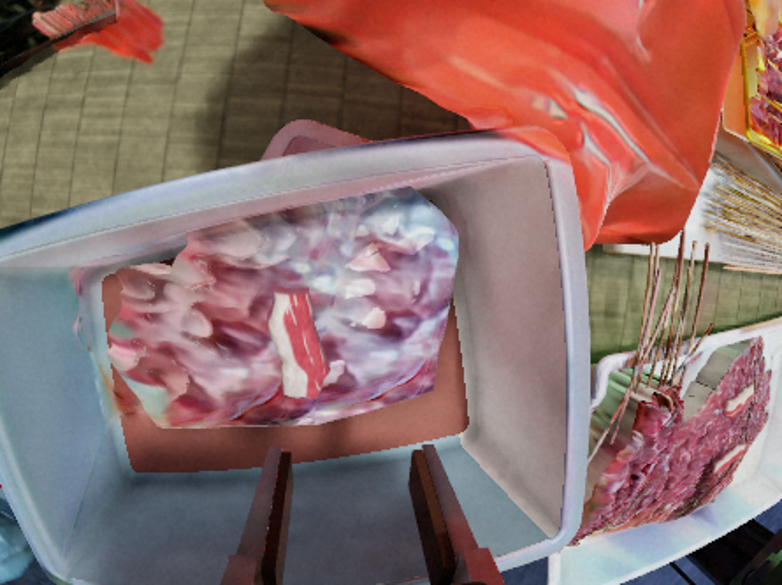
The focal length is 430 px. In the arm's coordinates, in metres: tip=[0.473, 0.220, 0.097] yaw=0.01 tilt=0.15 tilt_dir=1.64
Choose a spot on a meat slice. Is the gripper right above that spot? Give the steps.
Meat slice: at (289, 322)
Going straight down, the gripper lands at: (345, 375)
Offset right in the image: about -0.026 m
Offset up in the image: about 0.033 m
Image right, in the arm's axes = (cos(yaw), sin(yaw)) = (cos(0.01), sin(0.01)) = (1.000, 0.010)
Image up, in the arm's axes = (-sin(yaw), cos(yaw)) = (-0.010, 1.000)
Move = offset right * image right + offset up * image up = -0.026 * (1.000, 0.010) + 0.033 * (-0.010, 1.000) = (-0.026, 0.033) m
Target = tip + move = (0.473, 0.220) + (-0.026, 0.033) = (0.447, 0.253) m
Distance to move = sqrt((-0.026)^2 + 0.033^2) = 0.042 m
Lined up (within 0.02 m)? 0.042 >= 0.02, so no
